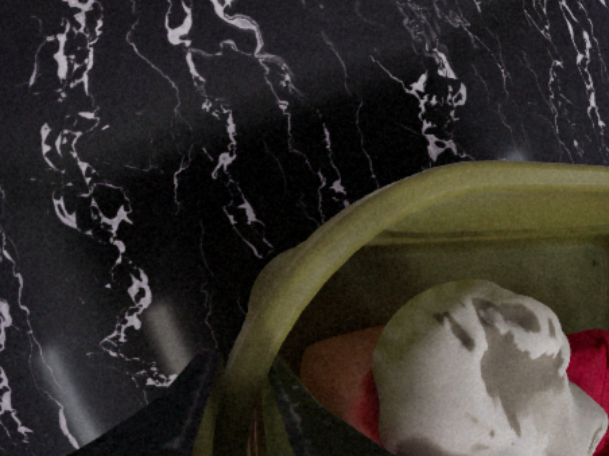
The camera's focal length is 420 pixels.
how far away is the spot at (586, 257) from the spot at (201, 155)
(in centimetres) 33.1 cm
Camera-wise, the spot at (319, 254) or the spot at (425, 332), which is closer? The spot at (319, 254)
For this image, determine the depth of the spot at (586, 257). (in centimetres) 31.9 cm
Less than 18 cm from the camera: is that where the spot at (201, 155) is? No
What's the depth of the spot at (186, 66) in this frame, in centimetres? 27.3 cm
The spot at (131, 292) from the spot at (217, 322), distance, in centimetres? 6.3 cm
